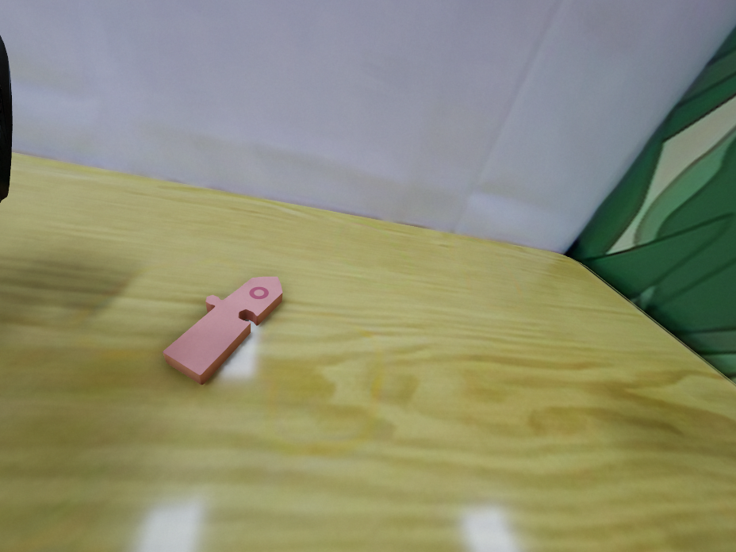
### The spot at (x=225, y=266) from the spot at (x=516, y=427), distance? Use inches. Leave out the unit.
7.1

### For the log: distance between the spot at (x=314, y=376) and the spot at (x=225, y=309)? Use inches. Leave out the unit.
2.2

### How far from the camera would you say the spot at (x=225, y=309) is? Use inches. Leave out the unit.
5.0

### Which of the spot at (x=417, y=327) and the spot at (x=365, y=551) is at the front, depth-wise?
spot at (x=365, y=551)

